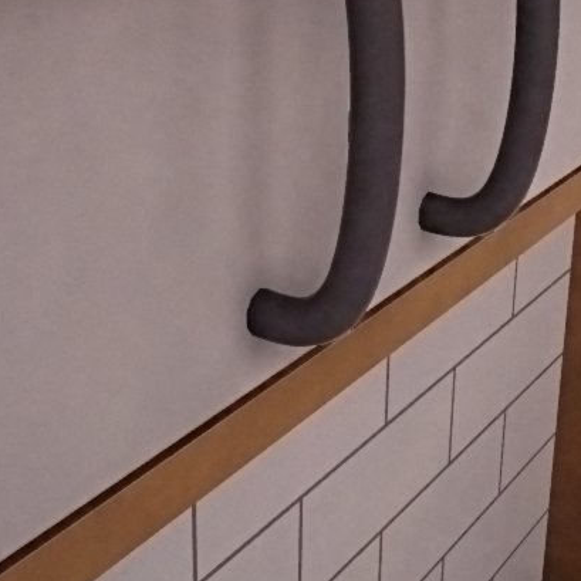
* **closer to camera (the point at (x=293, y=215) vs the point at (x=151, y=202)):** The point at (x=151, y=202)
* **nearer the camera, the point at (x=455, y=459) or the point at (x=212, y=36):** The point at (x=212, y=36)
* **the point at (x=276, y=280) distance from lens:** 18 cm
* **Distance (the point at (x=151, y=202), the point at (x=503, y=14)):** 11 cm
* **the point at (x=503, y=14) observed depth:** 23 cm
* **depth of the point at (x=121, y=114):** 14 cm
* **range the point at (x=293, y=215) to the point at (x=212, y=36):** 3 cm
